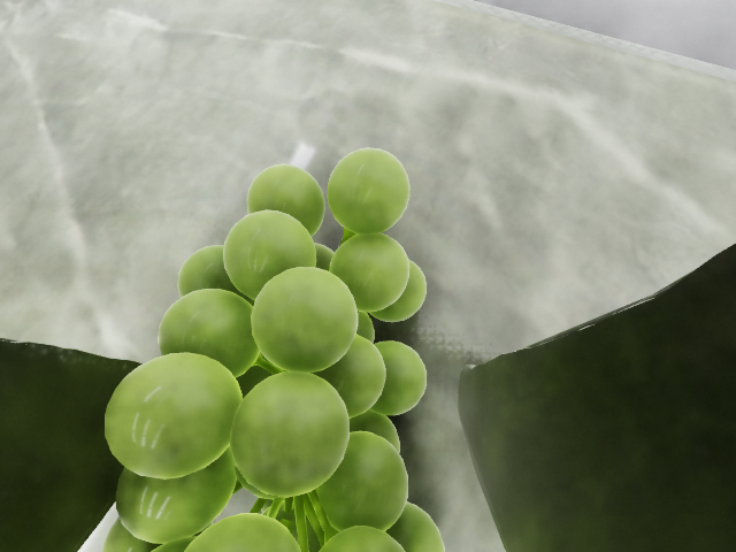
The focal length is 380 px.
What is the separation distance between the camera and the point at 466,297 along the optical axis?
4.73 inches

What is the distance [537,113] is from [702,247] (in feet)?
0.240

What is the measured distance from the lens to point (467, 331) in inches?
4.58

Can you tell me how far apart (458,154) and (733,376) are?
4.97 inches

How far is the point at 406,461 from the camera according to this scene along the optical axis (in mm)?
105

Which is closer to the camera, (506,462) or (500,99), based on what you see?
(506,462)

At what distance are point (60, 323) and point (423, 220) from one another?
0.407 ft

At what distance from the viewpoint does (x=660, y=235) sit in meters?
0.124

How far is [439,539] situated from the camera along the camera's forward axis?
0.260 ft

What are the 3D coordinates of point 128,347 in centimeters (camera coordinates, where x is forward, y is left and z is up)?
(12.0, 7.5, -2.3)

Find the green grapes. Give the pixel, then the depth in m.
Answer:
(234,404), 0.061 m

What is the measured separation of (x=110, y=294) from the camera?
0.415 feet

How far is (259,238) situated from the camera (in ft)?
0.236

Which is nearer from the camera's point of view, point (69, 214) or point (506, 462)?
point (506, 462)

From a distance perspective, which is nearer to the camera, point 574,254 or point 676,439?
point 676,439

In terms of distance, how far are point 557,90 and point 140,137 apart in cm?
16.5

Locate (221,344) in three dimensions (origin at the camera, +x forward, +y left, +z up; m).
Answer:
(0.070, 0.027, -0.013)

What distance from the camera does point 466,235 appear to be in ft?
0.419
